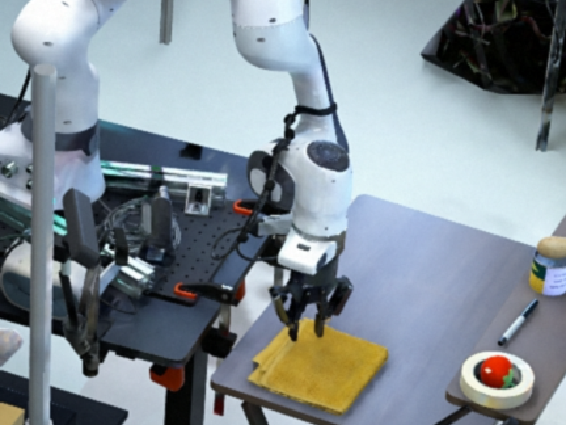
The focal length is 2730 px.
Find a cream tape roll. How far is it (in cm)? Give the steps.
Position in the image: (510, 402)
Opposite edges: (461, 373), (531, 387)
Apparent span = sqrt((531 - 461)^2 + (387 - 373)^2) = 71 px
True span: about 11.0 cm
Depth = focal length * true span / apparent span = 2730 * 11.0 / 71 = 423.0 cm
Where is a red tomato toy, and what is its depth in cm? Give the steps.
Position in the image: (498, 371)
Opposite edges: (481, 374), (512, 370)
Apparent span = sqrt((512 - 481)^2 + (374 - 370)^2) = 31 px
True span: about 4.8 cm
Depth = focal length * true span / apparent span = 2730 * 4.8 / 31 = 422.7 cm
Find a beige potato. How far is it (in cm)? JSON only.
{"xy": [548, 247], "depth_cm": 441.9}
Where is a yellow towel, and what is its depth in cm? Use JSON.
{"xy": [341, 375], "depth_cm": 439.4}
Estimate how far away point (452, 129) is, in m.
6.378
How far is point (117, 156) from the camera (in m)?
4.772
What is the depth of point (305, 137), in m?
4.324
